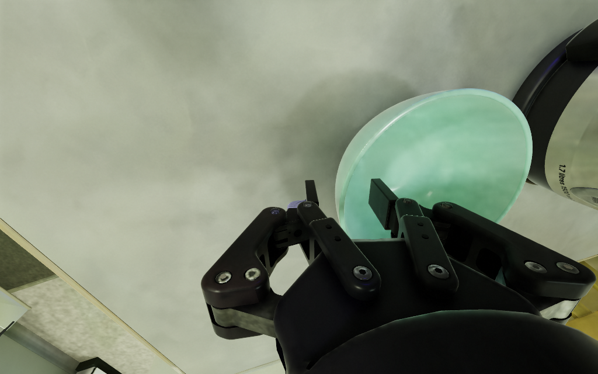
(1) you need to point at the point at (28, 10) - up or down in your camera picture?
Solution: up
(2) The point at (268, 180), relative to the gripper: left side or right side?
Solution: left
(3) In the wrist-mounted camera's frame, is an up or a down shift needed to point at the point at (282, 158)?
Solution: up
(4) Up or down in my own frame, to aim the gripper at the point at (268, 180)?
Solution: down
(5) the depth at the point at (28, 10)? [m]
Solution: 0.14 metres
